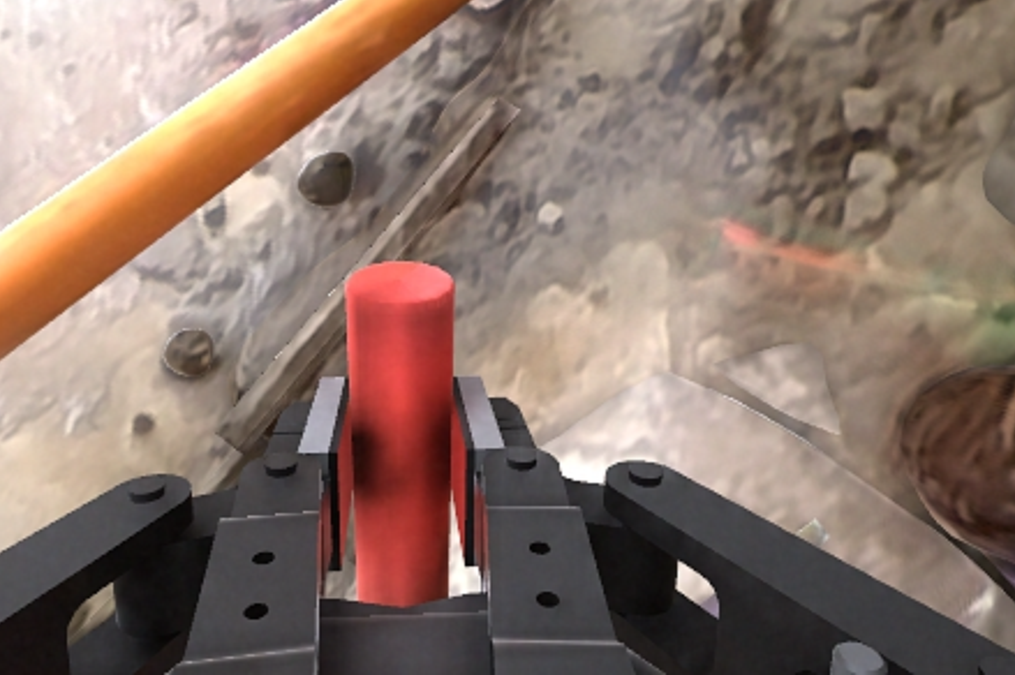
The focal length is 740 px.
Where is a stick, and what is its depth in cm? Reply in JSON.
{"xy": [264, 398], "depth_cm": 73.6}
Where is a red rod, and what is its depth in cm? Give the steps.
Location: (419, 444)
Opposite edges: (352, 434), (450, 434)
Span in the image = 450 - 352 = 98 px
Real span ≈ 1.9 cm
Depth = focal length * real span / span in the image = 740 * 1.9 / 98 = 14.3 cm
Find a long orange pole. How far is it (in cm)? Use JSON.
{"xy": [109, 209], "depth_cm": 62.5}
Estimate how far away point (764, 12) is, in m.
0.818
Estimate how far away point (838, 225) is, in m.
0.694
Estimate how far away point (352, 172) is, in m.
0.897
